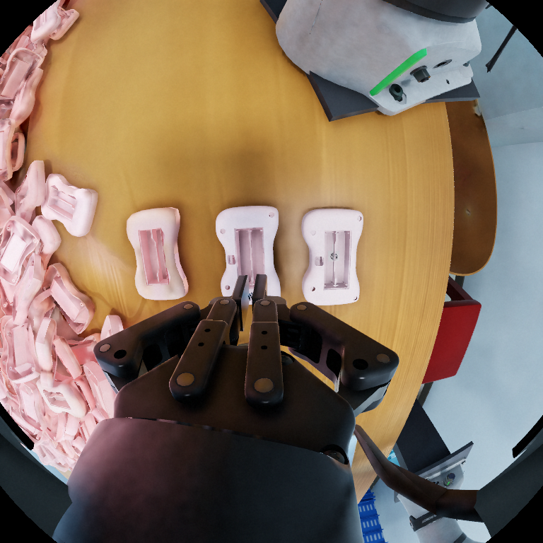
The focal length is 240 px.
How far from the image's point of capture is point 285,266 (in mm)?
213

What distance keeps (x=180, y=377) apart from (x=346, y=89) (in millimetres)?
229

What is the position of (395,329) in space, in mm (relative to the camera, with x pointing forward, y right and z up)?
(234, 137, -64)

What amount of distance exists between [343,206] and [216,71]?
174 millimetres

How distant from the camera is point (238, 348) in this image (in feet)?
0.301

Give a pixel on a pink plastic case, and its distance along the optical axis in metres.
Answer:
(329, 290), 0.201 metres

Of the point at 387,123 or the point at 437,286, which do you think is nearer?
the point at 387,123

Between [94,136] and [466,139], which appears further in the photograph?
[466,139]

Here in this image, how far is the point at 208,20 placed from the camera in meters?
0.140

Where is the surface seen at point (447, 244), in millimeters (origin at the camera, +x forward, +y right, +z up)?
(207, 189, 29)

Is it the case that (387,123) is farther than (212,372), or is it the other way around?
(387,123)

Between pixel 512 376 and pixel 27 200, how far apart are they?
55.26 inches

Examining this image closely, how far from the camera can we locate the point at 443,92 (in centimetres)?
14.6

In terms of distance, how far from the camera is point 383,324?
9.12 inches

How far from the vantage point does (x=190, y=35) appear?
145mm

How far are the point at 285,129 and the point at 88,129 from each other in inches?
8.29

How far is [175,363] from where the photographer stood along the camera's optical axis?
82mm

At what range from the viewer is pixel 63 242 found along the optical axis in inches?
8.04
